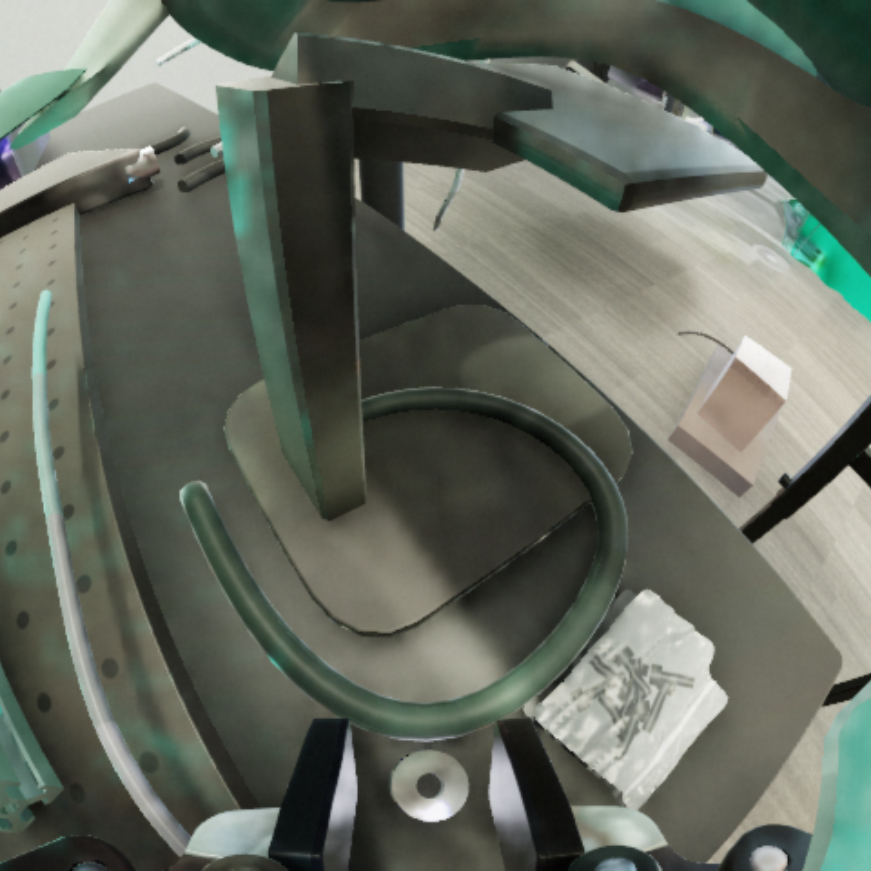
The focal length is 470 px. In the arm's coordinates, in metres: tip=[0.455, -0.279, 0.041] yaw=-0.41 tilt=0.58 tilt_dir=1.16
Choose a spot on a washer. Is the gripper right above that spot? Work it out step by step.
Washer: at (411, 773)
Spot straight below the gripper: (423, 756)
Error right in the picture ~ -0.003 m
Error up in the picture ~ -0.005 m
Picture right, in the arm's axes = (cos(yaw), sin(yaw)) = (cos(-0.41), sin(-0.41)) = (0.917, -0.399)
Picture up, in the arm's axes = (-sin(yaw), cos(yaw)) = (0.399, 0.917)
Move = error right * picture right + error up * picture up = -0.003 * (0.917, -0.399) + (-0.005) * (0.399, 0.917) = (-0.005, -0.003) m
New position = tip + move = (0.455, -0.279) + (-0.005, -0.003) = (0.450, -0.282) m
Length of the move = sqrt((-0.005)**2 + (-0.003)**2) = 0.006 m
Lined up (within 0.02 m)? 0.006 < 0.02, so yes
